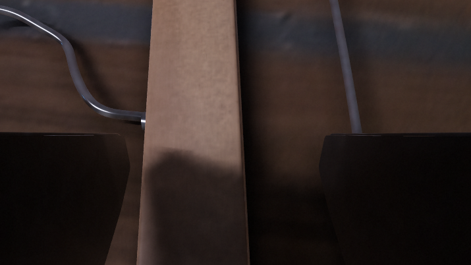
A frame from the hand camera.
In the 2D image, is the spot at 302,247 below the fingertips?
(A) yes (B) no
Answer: (A) yes
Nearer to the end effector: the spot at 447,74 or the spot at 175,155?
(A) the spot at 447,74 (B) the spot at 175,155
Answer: (B) the spot at 175,155
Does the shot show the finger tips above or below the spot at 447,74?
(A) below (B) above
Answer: (A) below
